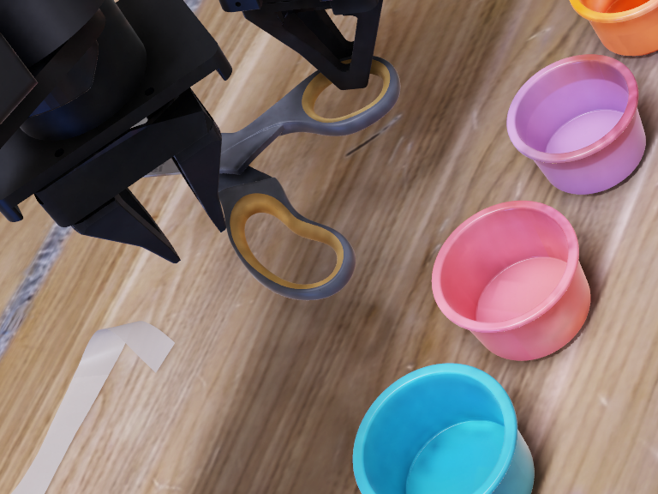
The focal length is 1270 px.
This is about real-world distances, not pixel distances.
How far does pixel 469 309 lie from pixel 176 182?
24.5 cm

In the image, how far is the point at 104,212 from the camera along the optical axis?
48.6 centimetres

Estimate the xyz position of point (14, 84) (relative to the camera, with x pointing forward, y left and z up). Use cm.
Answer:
(35.3, 8.7, 4.5)

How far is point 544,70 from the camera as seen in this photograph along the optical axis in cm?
62.7

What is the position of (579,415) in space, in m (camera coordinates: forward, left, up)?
(0.556, -0.110, -0.074)

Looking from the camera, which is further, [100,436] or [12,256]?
[12,256]

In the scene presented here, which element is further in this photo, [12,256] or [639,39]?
[12,256]

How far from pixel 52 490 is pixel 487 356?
9.78 inches

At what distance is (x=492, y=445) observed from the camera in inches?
22.12

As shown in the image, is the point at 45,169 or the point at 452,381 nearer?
the point at 45,169

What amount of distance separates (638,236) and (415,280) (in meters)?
0.114

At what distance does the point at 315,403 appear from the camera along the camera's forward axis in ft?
2.060

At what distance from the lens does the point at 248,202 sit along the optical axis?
23.94 inches

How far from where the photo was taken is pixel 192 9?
0.871 meters

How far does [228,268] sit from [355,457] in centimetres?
19.7

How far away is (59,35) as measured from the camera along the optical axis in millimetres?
370

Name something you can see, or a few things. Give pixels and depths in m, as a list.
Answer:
- pink cup (529, 293): 0.599 m
- grey scissors (236, 186): 0.614 m
- pale strip (152, 350): 0.695 m
- purple cup (593, 130): 0.637 m

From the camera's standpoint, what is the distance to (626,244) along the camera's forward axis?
595mm
